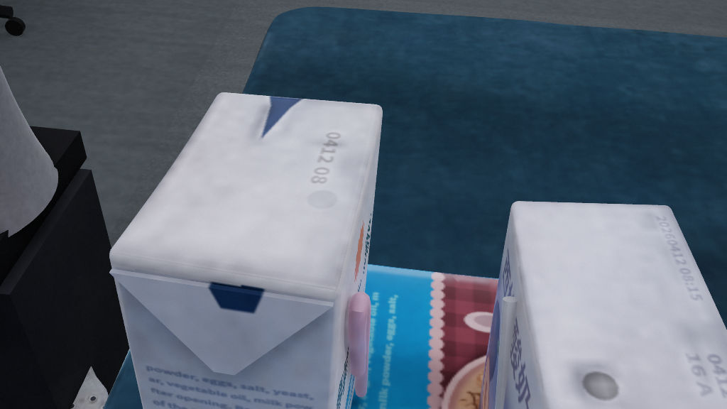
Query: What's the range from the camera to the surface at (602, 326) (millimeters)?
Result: 139
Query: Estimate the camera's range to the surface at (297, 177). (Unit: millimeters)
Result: 139
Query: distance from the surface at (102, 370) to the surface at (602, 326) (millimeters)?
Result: 585
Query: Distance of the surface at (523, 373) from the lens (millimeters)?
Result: 142
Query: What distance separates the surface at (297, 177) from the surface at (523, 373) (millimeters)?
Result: 63
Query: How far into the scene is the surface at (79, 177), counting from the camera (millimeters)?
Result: 554
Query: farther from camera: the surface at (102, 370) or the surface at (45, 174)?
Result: surface at (102, 370)
